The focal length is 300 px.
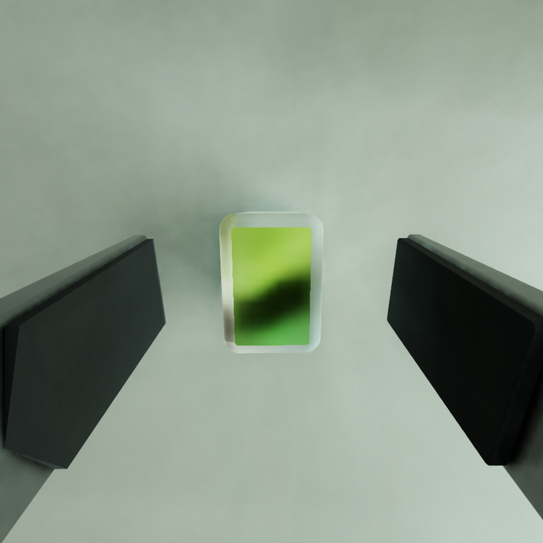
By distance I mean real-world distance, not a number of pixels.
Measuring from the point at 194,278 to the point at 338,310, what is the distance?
73mm

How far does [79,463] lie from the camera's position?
0.173 meters

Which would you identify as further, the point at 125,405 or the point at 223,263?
the point at 125,405

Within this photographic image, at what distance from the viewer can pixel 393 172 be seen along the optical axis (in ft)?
0.456

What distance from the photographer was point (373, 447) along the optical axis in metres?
0.168

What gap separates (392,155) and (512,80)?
0.059 metres

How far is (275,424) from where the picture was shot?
0.166 metres

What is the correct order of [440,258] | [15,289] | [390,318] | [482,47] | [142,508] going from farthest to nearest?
[142,508] > [15,289] > [482,47] > [390,318] > [440,258]

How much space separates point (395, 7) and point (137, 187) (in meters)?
0.135

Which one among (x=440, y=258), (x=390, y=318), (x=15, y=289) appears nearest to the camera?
(x=440, y=258)

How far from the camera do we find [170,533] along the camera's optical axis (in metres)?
0.182

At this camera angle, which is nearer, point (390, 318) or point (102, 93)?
point (390, 318)

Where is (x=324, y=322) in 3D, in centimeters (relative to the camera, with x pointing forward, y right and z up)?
(15.4, 2.7, -2.6)

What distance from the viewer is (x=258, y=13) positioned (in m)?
0.127

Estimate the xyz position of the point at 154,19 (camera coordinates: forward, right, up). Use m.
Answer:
(0.128, -0.049, 0.105)

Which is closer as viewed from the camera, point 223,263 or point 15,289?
point 223,263

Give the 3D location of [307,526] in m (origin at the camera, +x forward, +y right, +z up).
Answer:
(0.180, 0.021, -0.151)

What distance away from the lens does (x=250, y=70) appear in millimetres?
131

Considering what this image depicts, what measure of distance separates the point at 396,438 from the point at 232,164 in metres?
0.169

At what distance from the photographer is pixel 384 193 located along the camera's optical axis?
0.141 metres

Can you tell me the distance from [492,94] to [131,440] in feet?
0.812

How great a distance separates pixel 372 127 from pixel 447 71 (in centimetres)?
3.9

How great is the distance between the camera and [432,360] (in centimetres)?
7.0
